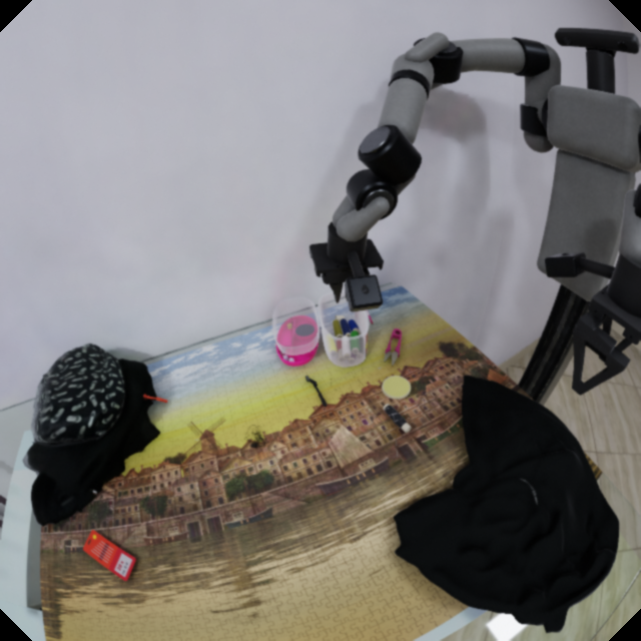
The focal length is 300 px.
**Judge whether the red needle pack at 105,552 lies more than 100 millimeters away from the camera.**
yes

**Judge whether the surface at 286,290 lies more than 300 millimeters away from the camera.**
yes

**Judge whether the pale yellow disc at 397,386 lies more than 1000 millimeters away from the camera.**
no

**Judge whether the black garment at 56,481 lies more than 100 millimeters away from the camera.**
yes

